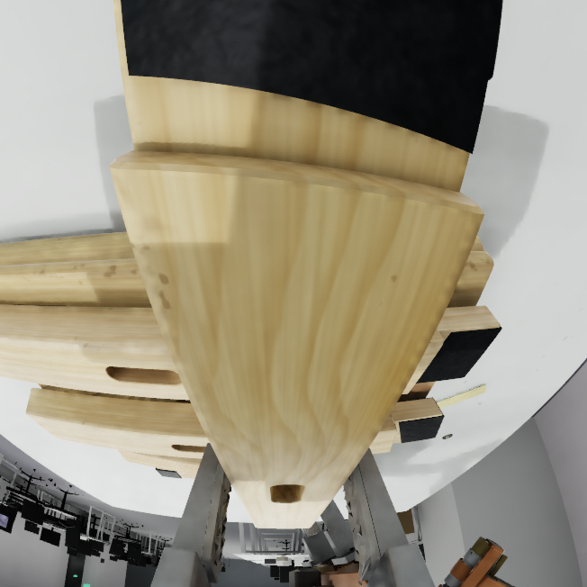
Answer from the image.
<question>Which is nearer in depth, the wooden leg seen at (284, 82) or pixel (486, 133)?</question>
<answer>The wooden leg seen at (284, 82)</answer>
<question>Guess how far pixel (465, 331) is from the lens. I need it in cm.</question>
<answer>10.9 centimetres</answer>
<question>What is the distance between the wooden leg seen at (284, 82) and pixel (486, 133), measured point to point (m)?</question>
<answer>0.116 metres</answer>
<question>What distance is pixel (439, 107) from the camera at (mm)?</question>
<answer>25 millimetres</answer>
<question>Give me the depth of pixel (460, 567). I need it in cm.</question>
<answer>40.1 centimetres</answer>
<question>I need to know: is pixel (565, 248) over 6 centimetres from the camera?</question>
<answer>Yes</answer>
